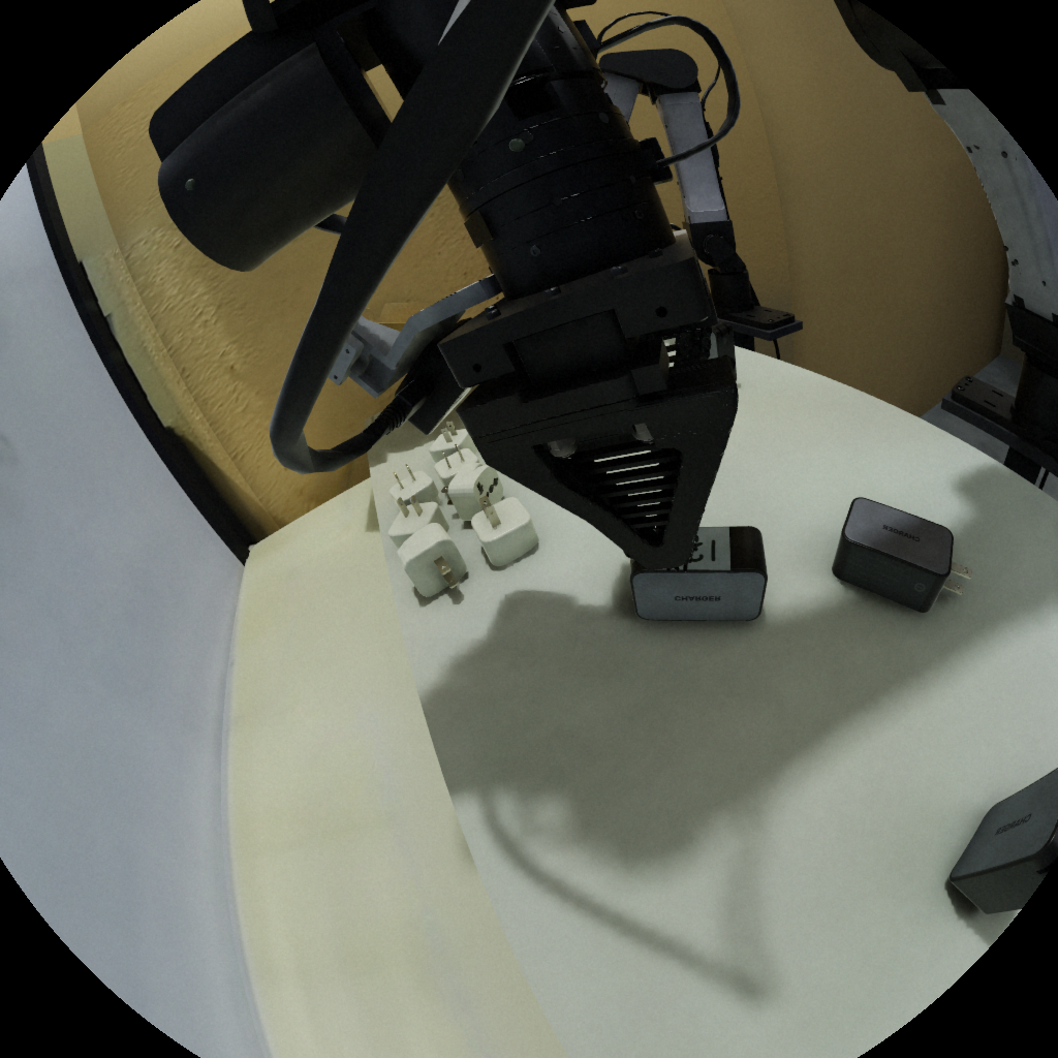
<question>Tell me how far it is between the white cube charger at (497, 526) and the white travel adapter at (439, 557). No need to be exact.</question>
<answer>4 cm</answer>
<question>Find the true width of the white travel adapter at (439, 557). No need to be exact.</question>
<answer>4 cm</answer>
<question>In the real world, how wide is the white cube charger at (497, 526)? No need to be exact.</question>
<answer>4 cm</answer>
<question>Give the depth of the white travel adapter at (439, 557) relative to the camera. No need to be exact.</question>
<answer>27 cm</answer>
